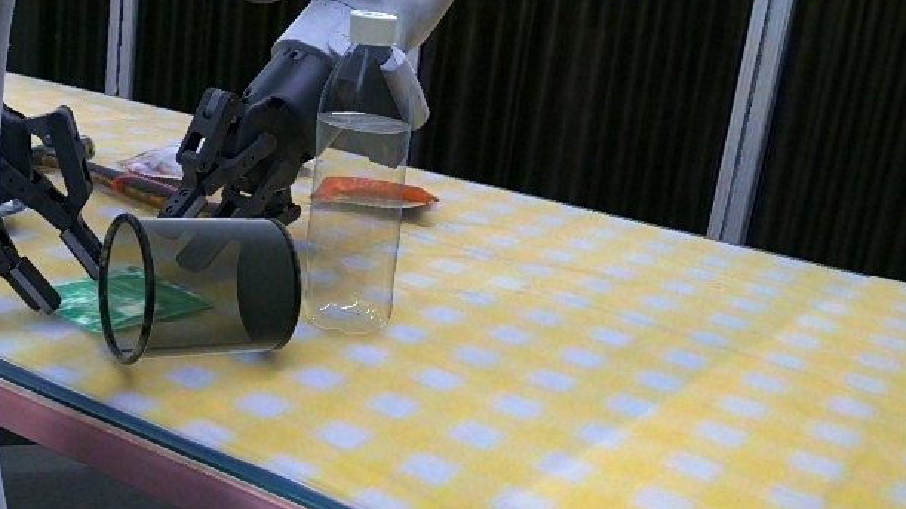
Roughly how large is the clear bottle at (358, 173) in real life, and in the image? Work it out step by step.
Physical size ~ 18.8 cm
Edge pixels: (343, 332), (372, 44)
Apparent size = sqrt((372 - 343)**2 + (332 - 44)**2) = 289 px
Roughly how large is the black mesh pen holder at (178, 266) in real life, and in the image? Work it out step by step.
Physical size ~ 12.8 cm
Edge pixels: (98, 288), (302, 288)
Apparent size = 302 - 98 = 204 px
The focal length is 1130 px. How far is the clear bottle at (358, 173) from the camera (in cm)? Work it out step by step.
Distance = focal length * physical size / apparent size = 1130 * 18.8 / 289 = 73.5 cm
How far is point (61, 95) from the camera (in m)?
1.46
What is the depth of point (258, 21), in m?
1.72
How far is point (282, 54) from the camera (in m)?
0.85
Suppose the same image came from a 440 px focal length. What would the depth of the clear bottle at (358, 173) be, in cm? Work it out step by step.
Distance = focal length * physical size / apparent size = 440 * 18.8 / 289 = 28.6 cm
